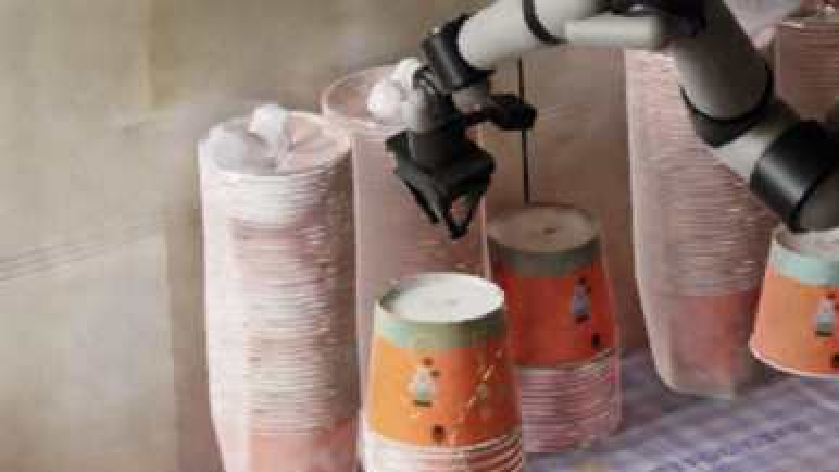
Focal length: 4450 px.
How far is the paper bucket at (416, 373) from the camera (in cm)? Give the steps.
True size ≈ 14.6 cm
Edges: (369, 365), (512, 365)
Apparent size = 512 - 369 = 143 px
Distance = focal length × true size / apparent size = 4450 × 14.6 / 143 = 454.3 cm
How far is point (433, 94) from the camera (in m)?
4.275
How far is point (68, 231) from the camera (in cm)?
477.5
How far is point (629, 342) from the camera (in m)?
5.273
